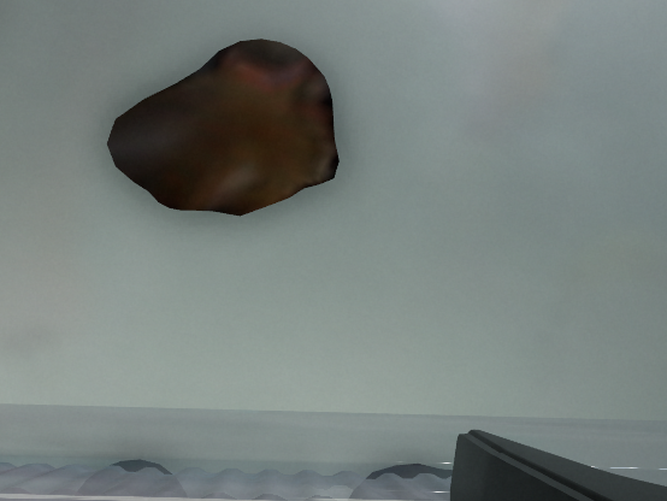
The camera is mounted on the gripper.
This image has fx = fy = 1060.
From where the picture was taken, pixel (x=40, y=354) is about nineteen centimetres away.
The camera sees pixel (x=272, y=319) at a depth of nineteen centimetres.
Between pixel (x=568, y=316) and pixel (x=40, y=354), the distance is ten centimetres.
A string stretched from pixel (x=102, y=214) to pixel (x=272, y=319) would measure four centimetres.
